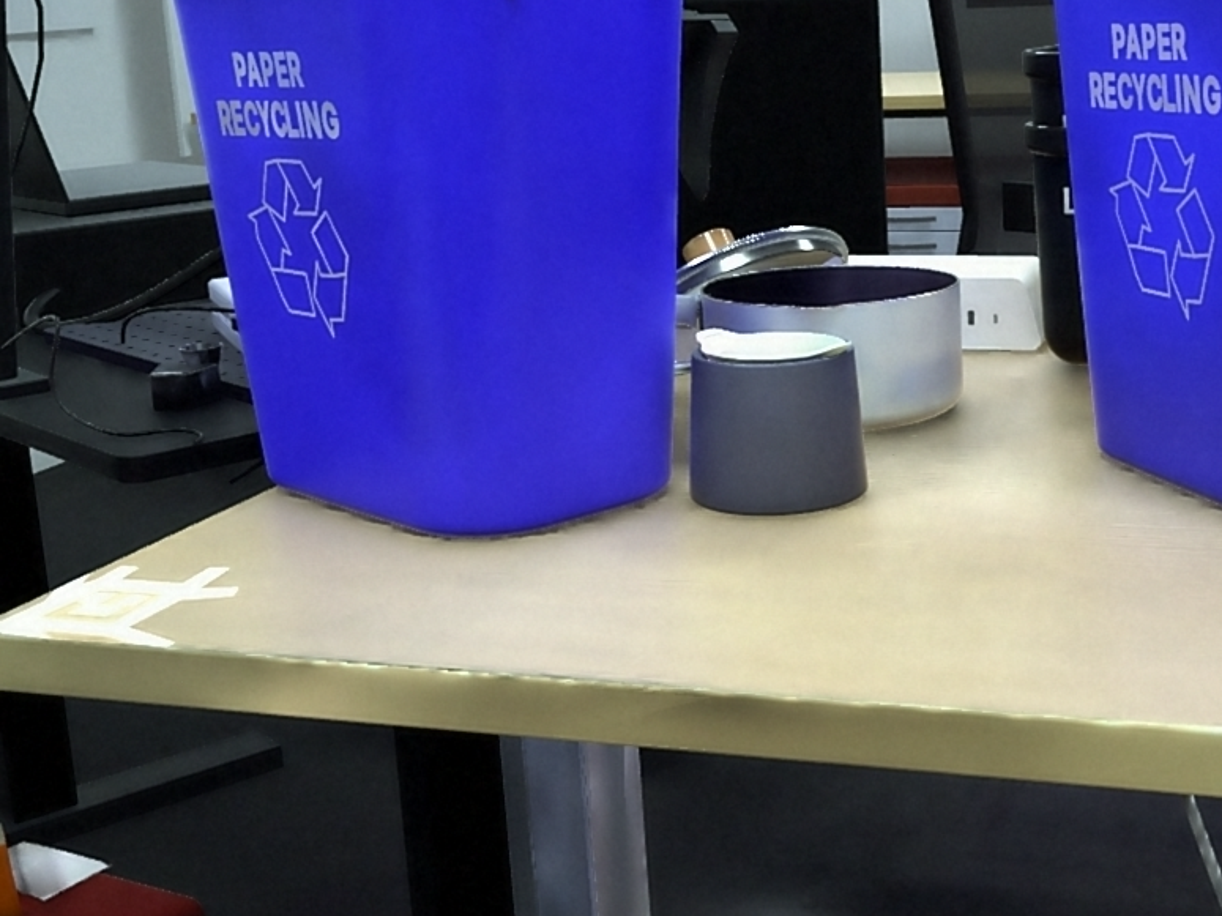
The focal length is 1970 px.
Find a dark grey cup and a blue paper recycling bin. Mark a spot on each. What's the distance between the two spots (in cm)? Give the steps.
Dark grey cup: at (792, 415), depth: about 100.8 cm
Blue paper recycling bin: at (448, 333), depth: about 96.5 cm
Difference across the image: about 17.3 cm
Depth difference = 100.8 - 96.5 = 4.3 cm
Distance = sqrt(difference across the image^2 + depth difference^2) = sqrt(17.3^2 + 4.3^2) = 17.8 cm
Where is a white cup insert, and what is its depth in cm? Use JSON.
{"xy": [735, 349], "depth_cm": 107.0}
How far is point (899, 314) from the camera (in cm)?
117.1
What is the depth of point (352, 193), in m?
0.97
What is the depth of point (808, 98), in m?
2.91
